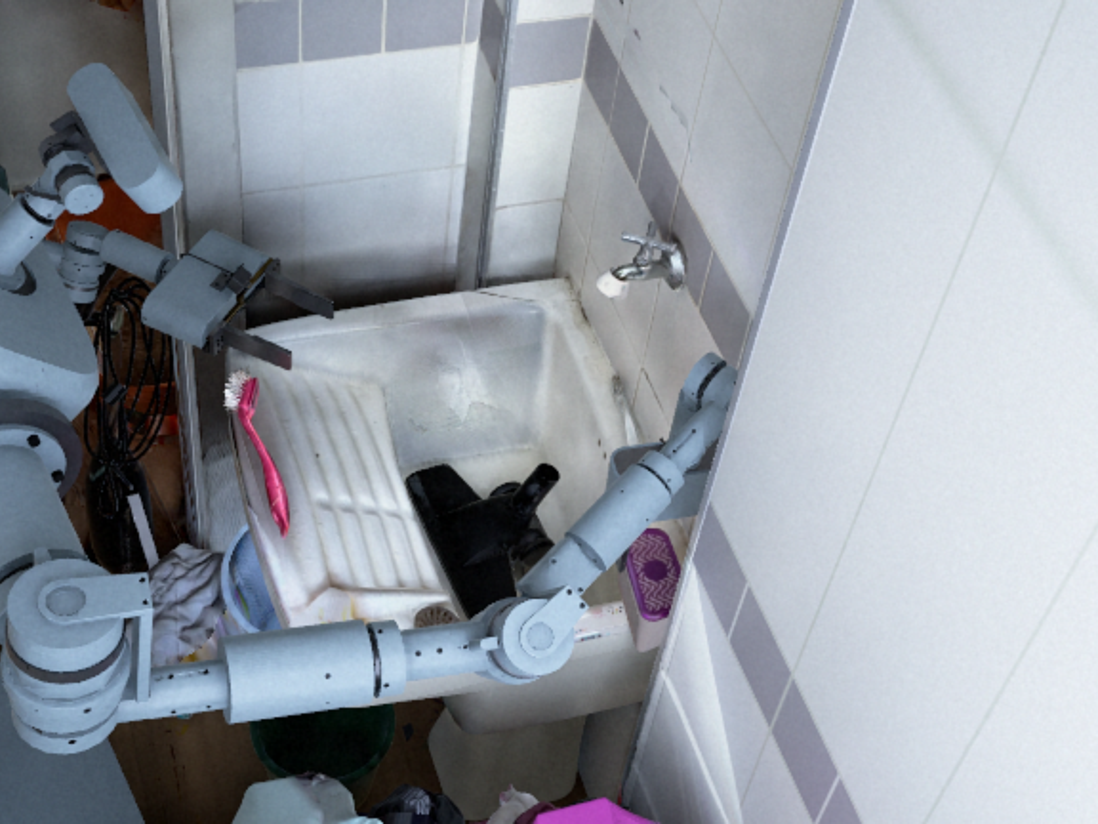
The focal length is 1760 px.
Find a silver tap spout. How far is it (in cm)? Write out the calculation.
Location: (673, 269)
Edges: (596, 277), (685, 265)
Size in pixels = sqrt((685 - 596)^2 + (277 - 265)^2) = 90 px
Actual size: about 10.3 cm
Depth = focal length * actual size / size in pixels = 1760 * 10.3 / 90 = 201.4 cm
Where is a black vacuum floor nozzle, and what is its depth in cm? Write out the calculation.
Location: (467, 540)
Edges: (434, 549), (550, 491)
Size in pixels = sqrt((550 - 434)^2 + (549 - 491)^2) = 130 px
Actual size: about 18.0 cm
Depth = focal length * actual size / size in pixels = 1760 * 18.0 / 130 = 243.7 cm
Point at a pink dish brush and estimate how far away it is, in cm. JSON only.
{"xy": [239, 403], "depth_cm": 217.0}
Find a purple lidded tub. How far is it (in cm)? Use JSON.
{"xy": [650, 632], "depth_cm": 201.5}
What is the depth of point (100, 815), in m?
2.307
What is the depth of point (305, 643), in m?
1.479
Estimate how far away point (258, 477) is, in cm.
213.7
